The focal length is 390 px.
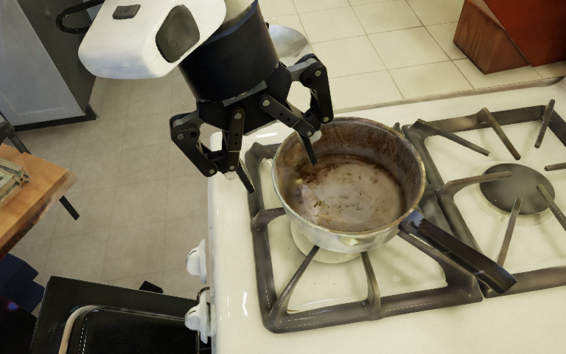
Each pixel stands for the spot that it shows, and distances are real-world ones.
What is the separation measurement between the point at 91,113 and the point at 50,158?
29.1 centimetres

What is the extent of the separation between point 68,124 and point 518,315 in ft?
7.089

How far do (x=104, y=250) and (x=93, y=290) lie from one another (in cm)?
77.6

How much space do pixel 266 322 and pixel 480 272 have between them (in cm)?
20.5

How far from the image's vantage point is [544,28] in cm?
57.2

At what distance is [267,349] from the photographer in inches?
15.27

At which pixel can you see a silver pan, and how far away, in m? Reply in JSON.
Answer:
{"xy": [373, 156], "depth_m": 0.488}

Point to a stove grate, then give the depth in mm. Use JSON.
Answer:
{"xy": [416, 133], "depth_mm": 557}

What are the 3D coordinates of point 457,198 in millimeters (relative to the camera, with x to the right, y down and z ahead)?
(226, 27, 510)

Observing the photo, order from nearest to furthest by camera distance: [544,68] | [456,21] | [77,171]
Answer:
1. [544,68]
2. [456,21]
3. [77,171]

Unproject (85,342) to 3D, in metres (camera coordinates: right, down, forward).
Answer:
(-0.356, 0.299, 0.713)

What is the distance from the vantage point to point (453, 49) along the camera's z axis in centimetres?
67.5

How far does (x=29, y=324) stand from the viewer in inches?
34.24

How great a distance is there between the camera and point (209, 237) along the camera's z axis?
1.891 ft

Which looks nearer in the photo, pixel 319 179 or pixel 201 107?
pixel 201 107

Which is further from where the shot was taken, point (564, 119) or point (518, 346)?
point (564, 119)

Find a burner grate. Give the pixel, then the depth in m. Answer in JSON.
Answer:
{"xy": [464, 293], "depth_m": 0.404}

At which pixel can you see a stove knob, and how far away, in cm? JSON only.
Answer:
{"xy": [198, 268], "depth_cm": 52.0}

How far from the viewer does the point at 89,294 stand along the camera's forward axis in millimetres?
811

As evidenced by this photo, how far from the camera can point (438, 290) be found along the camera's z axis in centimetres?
41.2

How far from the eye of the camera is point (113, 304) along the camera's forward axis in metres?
0.829
